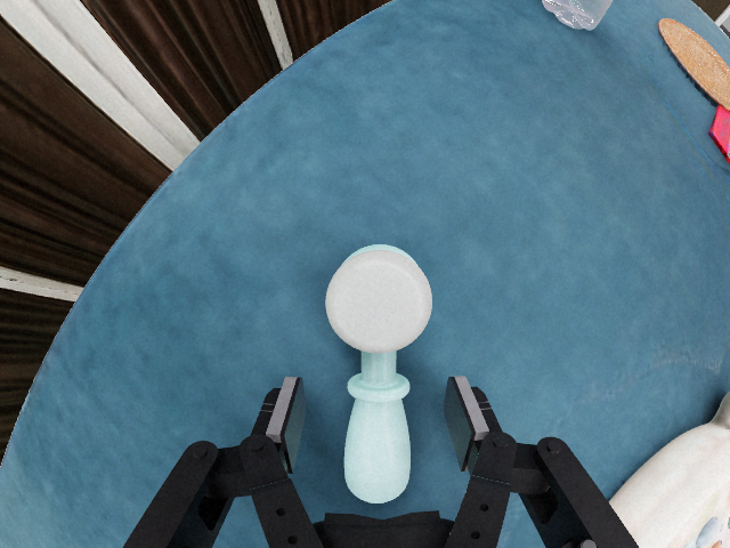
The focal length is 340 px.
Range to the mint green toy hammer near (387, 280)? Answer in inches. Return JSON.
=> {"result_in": 4.0}
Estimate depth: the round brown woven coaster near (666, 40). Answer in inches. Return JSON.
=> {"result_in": 8.0}
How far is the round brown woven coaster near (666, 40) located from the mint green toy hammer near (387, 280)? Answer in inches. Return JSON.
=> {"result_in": 17.3}
